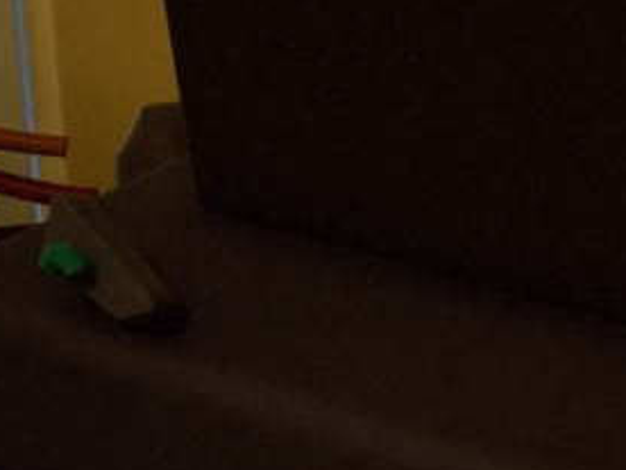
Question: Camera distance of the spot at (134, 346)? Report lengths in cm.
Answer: 32.2 cm

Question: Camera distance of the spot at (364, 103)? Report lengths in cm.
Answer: 33.3 cm

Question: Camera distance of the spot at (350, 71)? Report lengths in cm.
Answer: 33.1 cm

